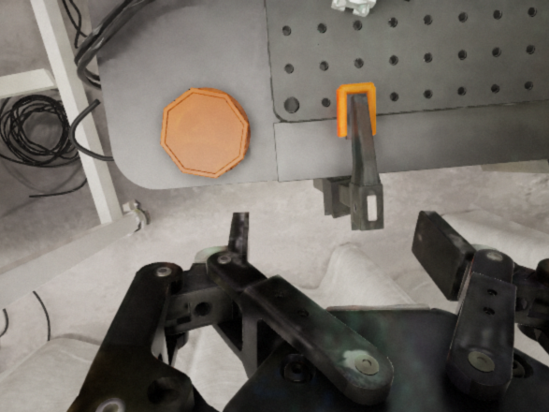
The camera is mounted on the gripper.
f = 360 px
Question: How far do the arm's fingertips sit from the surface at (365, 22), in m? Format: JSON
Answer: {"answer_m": 0.171}

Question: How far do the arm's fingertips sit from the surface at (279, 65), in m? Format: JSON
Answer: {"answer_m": 0.145}

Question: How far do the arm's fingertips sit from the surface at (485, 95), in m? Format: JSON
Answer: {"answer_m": 0.190}

